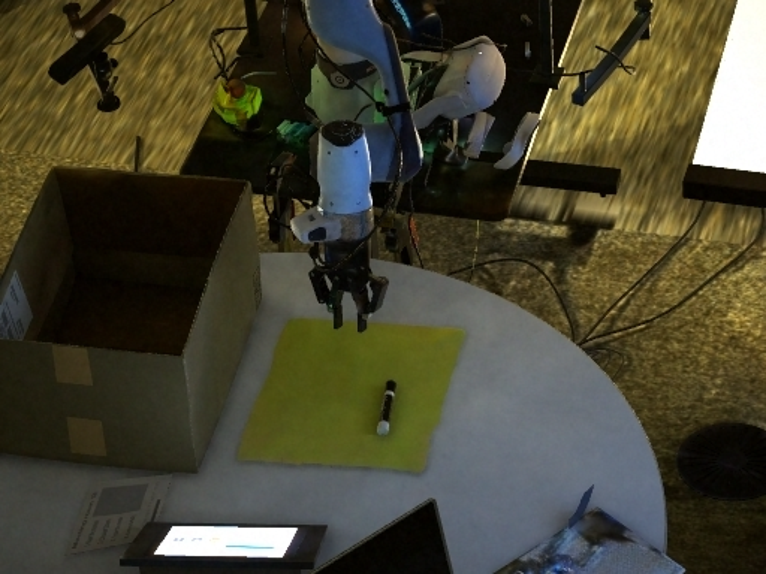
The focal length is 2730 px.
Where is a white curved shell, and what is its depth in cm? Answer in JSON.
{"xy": [525, 132], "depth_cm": 482.3}
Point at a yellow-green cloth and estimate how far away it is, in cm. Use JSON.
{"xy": [332, 422], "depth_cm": 456.6}
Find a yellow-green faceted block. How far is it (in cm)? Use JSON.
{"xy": [234, 102], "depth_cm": 503.7}
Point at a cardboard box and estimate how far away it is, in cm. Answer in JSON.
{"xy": [121, 272], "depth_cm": 487.1}
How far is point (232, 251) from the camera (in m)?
4.612
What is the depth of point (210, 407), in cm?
454.3
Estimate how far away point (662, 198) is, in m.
6.103
